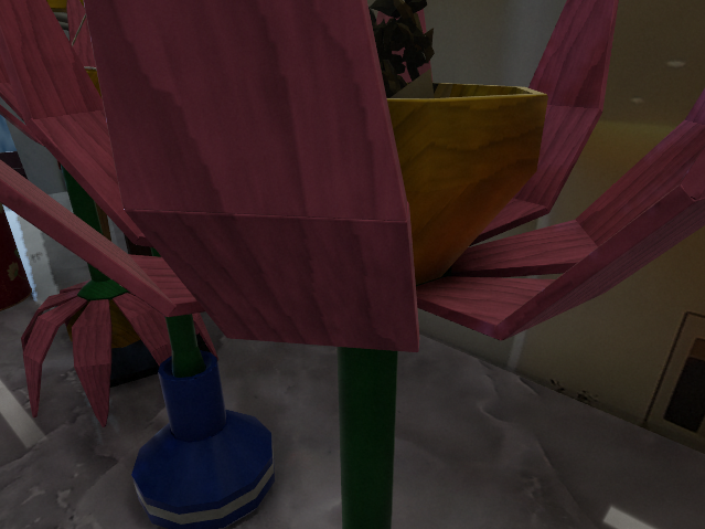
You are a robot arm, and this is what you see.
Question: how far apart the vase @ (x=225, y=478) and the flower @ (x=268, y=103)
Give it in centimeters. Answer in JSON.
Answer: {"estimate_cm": 29.0}

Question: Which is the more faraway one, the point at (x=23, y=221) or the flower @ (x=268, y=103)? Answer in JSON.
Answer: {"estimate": "point at (x=23, y=221)"}

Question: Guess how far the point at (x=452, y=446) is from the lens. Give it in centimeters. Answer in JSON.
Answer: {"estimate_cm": 34.7}

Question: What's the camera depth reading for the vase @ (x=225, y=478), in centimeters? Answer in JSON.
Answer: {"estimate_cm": 27.9}

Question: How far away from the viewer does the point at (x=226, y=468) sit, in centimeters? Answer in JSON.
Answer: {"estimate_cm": 28.2}

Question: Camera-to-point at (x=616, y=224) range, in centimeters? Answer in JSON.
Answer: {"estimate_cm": 8.5}

